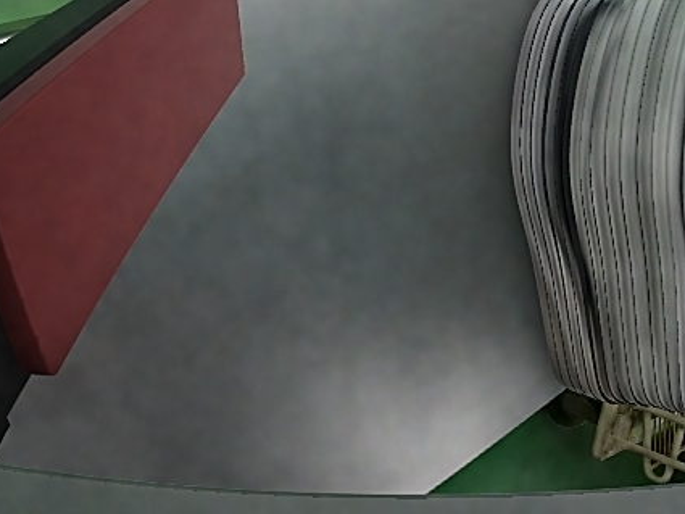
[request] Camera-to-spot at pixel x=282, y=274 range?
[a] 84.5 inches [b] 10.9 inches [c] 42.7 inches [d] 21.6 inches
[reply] b
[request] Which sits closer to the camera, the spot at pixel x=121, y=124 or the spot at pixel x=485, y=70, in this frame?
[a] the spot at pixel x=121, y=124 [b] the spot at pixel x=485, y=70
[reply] a
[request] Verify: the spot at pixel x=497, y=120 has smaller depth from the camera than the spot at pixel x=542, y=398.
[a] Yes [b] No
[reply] a
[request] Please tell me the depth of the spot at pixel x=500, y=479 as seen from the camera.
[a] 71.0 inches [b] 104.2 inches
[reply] a
